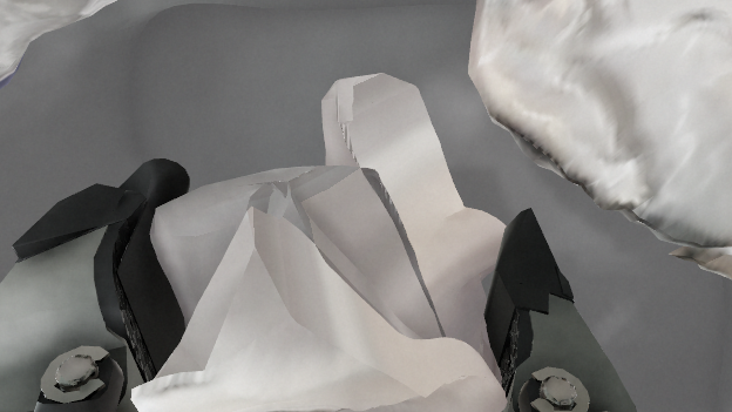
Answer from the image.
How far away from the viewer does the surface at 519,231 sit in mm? ~119mm.
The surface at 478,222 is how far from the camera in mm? ~131mm.
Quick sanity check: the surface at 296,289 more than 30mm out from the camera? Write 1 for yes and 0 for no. 1
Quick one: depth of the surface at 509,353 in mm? ~109mm.
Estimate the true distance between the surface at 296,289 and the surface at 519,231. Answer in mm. ~68mm.
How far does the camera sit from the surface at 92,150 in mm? ~210mm.
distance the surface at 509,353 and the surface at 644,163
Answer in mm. ~46mm.
